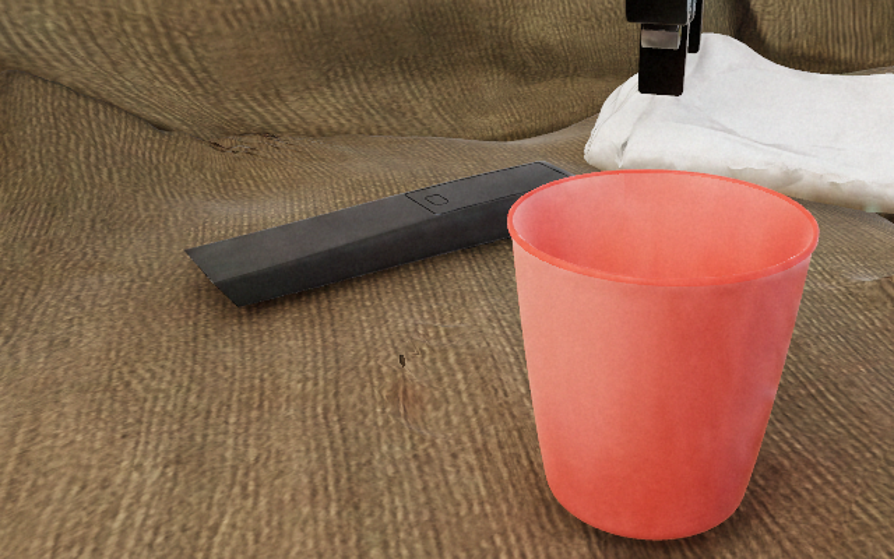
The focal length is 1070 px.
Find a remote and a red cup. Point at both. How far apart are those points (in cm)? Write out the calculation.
Remote: pixel (398, 225), depth ≈ 45.6 cm
Red cup: pixel (687, 257), depth ≈ 31.2 cm
Difference in the image plane ≈ 9.2 cm
Depth difference = 45.6 - 31.2 = 14.4 cm
Distance = √(difference in the image plane² + depth difference²) = √(9.2² + 14.4²) = 17.1 cm
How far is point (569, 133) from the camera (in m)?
0.65
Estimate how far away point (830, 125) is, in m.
0.56
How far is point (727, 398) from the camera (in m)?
0.26
